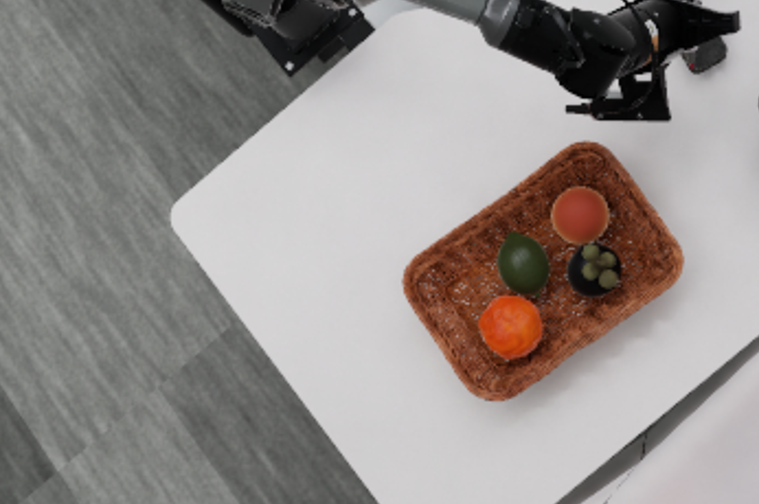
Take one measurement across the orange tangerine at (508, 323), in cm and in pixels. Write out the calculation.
Actual span ≈ 7.3 cm
Edges: (489, 303), (533, 348)
Span in the image = sqrt((533 - 489)^2 + (348 - 303)^2) = 63 px
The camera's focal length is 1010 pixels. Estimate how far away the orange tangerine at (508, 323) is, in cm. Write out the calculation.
Depth = focal length * actual span / span in the image = 1010 * 7.3 / 63 = 117.0 cm
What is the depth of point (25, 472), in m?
2.126
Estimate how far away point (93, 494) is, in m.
2.095
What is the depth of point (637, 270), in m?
1.213
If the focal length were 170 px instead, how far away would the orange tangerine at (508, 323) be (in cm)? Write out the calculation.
Depth = focal length * actual span / span in the image = 170 * 7.3 / 63 = 19.7 cm
